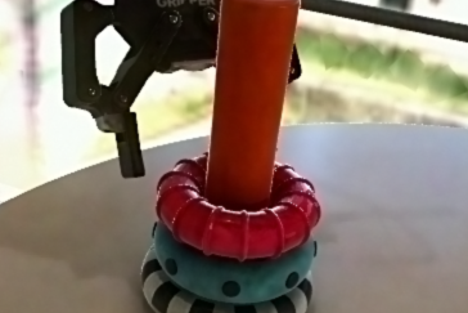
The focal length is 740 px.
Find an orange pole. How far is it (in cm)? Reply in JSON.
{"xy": [259, 70], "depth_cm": 37.4}
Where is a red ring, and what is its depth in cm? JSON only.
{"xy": [184, 208], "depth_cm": 40.0}
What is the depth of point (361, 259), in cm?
51.5
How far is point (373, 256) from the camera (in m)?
0.520
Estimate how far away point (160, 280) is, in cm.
43.1
